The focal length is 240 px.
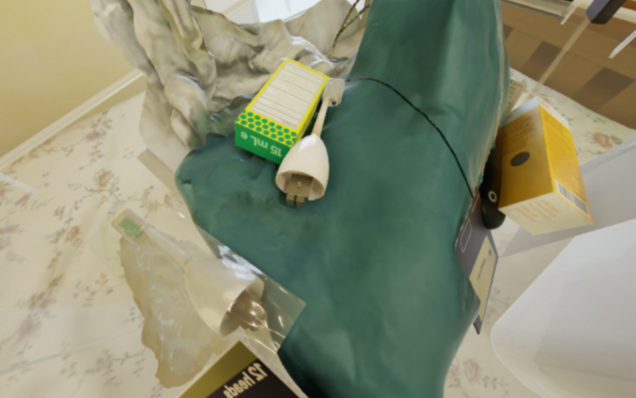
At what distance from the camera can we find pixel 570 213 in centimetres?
19.5

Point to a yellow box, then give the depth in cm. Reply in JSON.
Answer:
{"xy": [294, 106], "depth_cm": 19.5}

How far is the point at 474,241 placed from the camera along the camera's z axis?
204 millimetres

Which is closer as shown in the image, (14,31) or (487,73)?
(487,73)

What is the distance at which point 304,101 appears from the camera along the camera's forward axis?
0.201 meters

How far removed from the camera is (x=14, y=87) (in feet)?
1.966

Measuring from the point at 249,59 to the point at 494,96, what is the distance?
8.98 inches

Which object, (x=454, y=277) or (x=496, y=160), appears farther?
(x=496, y=160)

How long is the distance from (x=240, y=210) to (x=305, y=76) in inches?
5.34

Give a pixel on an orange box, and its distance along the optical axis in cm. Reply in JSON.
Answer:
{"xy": [559, 189], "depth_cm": 19.2}

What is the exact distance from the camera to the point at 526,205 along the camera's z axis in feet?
0.673

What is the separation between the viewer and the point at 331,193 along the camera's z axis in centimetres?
17.9

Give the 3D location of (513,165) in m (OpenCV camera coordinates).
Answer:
(0.186, -0.032, 0.232)

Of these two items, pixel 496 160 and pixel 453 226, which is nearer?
pixel 453 226

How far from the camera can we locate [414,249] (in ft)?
0.512

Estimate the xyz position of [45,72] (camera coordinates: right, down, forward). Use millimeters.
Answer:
(-730, -340, 612)

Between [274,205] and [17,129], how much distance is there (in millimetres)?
991

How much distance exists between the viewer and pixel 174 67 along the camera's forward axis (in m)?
0.204

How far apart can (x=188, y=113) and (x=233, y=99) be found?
53 millimetres
